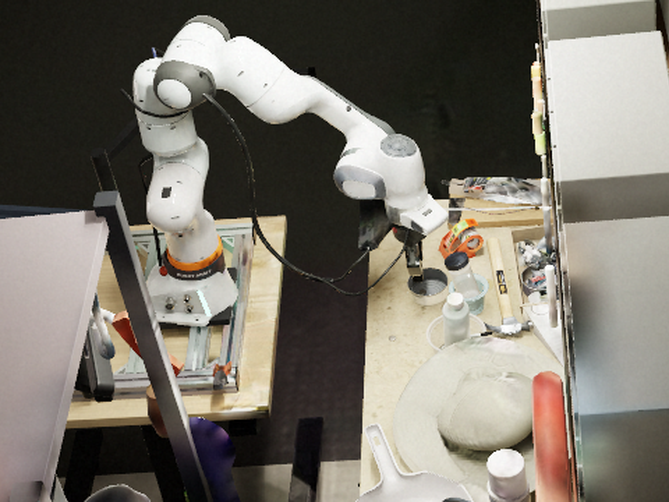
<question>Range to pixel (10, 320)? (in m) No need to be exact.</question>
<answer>2.0 metres.</answer>
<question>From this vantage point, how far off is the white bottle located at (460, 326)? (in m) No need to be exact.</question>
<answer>3.0 metres.</answer>
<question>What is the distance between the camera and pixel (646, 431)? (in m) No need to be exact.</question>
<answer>1.7 metres.</answer>
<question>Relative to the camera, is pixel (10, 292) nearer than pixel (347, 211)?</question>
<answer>Yep.</answer>
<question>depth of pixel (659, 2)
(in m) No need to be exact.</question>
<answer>3.0 metres.</answer>
